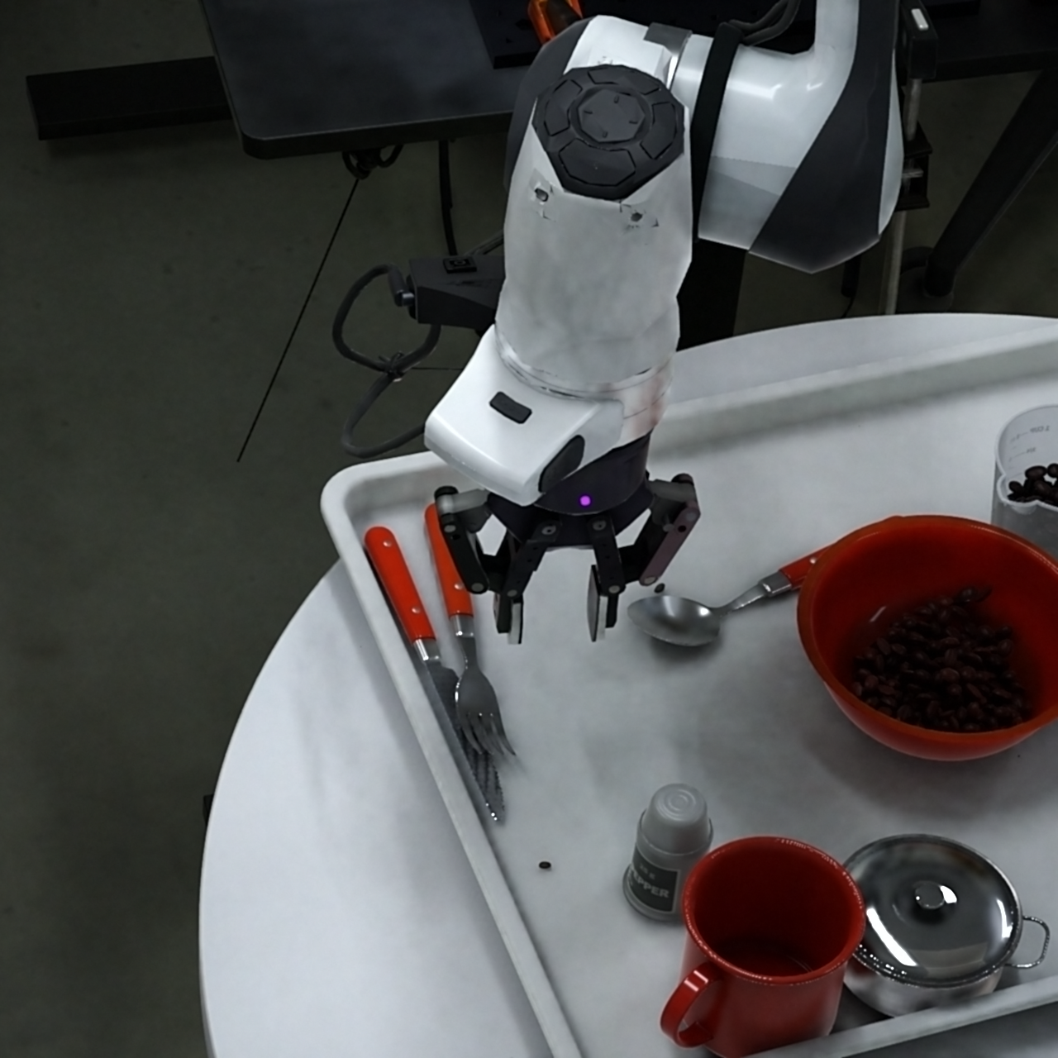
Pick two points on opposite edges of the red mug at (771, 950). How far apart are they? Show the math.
Actual span: about 7.9 cm
Edges: (686, 935), (846, 963)
Apparent span = sqrt((846 - 686)^2 + (963 - 935)^2) = 162 px
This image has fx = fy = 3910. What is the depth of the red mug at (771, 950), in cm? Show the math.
Distance from the camera = focal length * actual span / apparent span = 3910 * 7.9 / 162 = 190.7 cm
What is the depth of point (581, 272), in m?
1.790
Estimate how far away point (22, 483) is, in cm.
318.2
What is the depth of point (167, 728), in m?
3.018
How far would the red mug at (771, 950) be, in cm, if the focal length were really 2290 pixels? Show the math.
Distance from the camera = focal length * actual span / apparent span = 2290 * 7.9 / 162 = 111.7 cm
